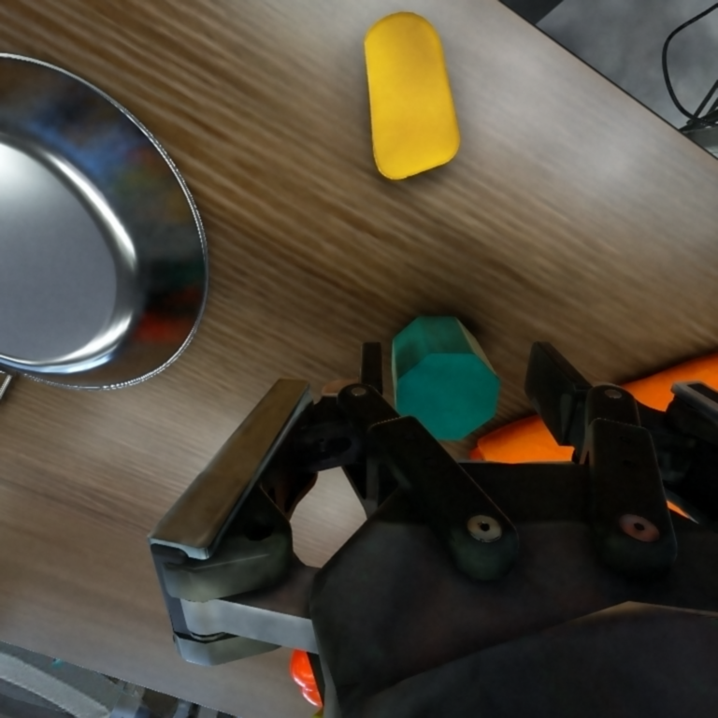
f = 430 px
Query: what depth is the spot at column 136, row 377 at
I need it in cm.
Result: about 20.2 centimeters
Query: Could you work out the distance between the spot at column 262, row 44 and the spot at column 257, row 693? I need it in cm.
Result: about 39.5 centimeters
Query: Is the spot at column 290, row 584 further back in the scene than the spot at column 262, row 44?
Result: no
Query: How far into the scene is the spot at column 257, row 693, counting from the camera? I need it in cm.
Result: about 31.4 centimeters
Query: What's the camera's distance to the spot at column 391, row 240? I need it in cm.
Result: about 17.5 centimeters
